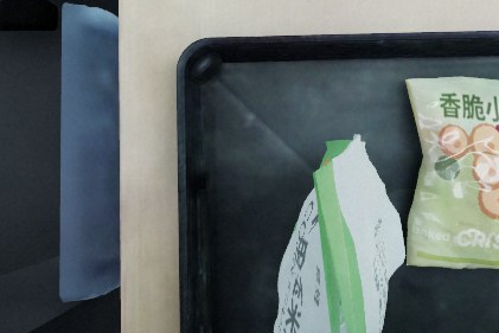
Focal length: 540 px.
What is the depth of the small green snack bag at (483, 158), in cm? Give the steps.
True span ≈ 11.2 cm
Endpoints: (483, 78), (484, 267)
Apparent span = sqrt((484 - 483)^2 + (267 - 78)^2) = 189 px
Distance = focal length * true span / apparent span = 540 * 11.2 / 189 = 32.0 cm
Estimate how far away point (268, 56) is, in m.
0.33
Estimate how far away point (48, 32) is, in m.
1.00
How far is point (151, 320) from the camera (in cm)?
33.3
